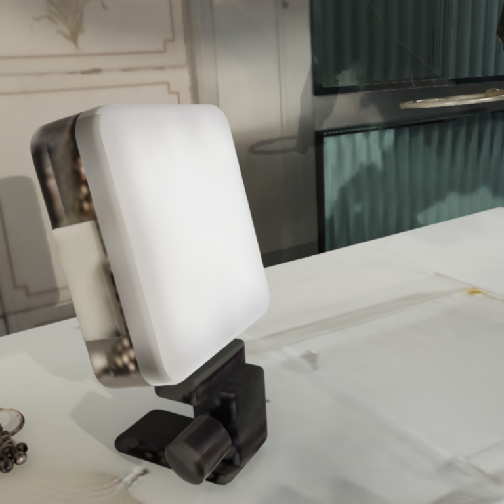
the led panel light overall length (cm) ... 11.0
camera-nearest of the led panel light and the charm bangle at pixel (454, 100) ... led panel light
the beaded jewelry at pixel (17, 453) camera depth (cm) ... 18.7
